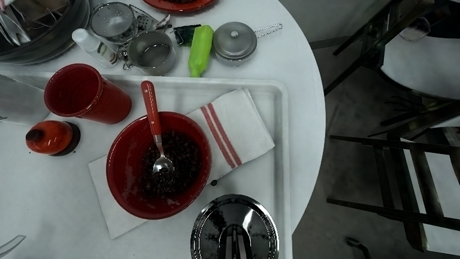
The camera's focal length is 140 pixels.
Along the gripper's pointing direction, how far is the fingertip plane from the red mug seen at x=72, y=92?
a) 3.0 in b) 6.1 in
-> a) 3.0 in
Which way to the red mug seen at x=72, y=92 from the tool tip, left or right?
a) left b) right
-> a) left
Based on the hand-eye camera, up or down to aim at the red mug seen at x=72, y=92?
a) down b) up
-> b) up
